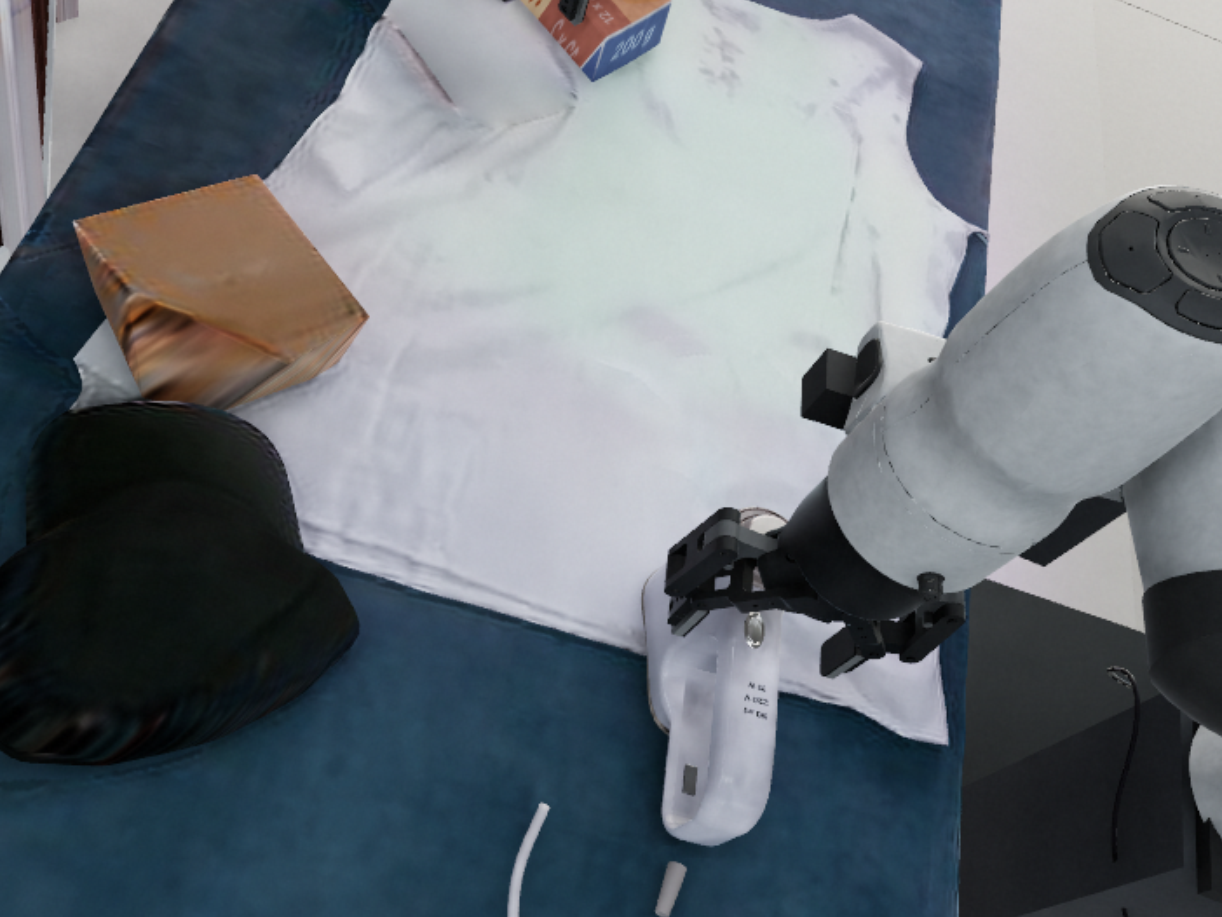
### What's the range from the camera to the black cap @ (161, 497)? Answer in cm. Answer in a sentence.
The distance between the lens and the black cap @ (161, 497) is 68.6 cm.

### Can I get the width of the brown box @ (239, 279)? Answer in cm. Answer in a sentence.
Edge to edge, the brown box @ (239, 279) spans 13.9 cm.

